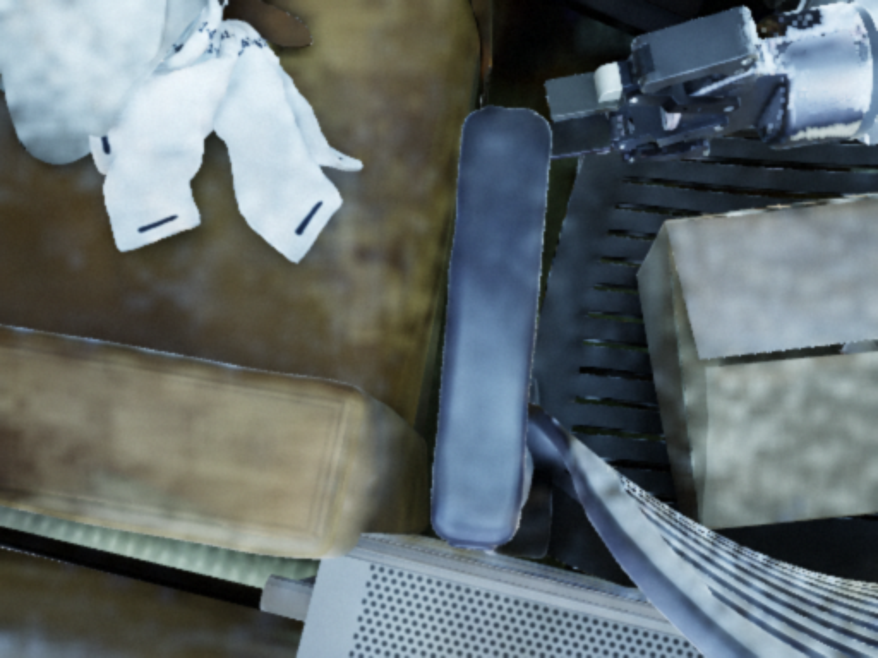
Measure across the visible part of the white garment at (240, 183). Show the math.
Physical size ≈ 20.2 cm
Opposite edges: (136, 92), (310, 244)
Size in pixels = √((310 − 136)² + (244 − 92)²) = 231 px
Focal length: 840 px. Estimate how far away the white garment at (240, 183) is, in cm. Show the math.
Depth = focal length × physical size ÷ size in pixels = 840 × 20.2 ÷ 231 = 73.5 cm
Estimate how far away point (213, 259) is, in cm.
77.9
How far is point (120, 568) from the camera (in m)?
1.03
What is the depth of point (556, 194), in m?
1.26
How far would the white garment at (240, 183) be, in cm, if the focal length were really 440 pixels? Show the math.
Depth = focal length × physical size ÷ size in pixels = 440 × 20.2 ÷ 231 = 38.5 cm
